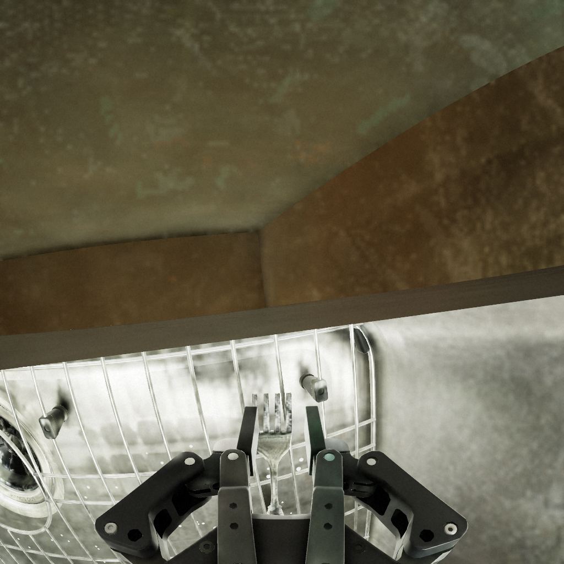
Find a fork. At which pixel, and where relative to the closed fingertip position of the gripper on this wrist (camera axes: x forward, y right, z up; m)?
(280, 442), offset (0.018, -0.001, -0.028)

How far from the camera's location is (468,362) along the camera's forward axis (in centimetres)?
13.2

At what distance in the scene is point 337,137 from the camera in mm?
274

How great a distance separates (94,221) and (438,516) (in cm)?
60.3

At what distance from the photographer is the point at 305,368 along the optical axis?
0.670ft

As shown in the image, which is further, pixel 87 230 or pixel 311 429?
pixel 87 230

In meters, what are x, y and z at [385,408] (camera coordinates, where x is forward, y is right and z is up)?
(0.199, 0.083, -0.102)

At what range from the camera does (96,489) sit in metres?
0.149

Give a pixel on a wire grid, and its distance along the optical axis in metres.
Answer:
(361, 338), 0.195 metres

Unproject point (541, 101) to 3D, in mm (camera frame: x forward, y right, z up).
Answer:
(99, 172, 120)

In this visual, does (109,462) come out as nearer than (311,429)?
No

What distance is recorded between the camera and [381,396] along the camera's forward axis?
20.2 cm

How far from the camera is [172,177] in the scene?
330mm

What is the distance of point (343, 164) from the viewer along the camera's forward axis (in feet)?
1.171

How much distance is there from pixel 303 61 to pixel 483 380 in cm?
23.1

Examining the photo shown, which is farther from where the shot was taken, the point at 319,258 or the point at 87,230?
the point at 87,230

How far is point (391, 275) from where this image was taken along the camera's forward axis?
28.5cm

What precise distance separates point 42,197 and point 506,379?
51.0cm

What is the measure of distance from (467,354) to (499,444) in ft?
0.200
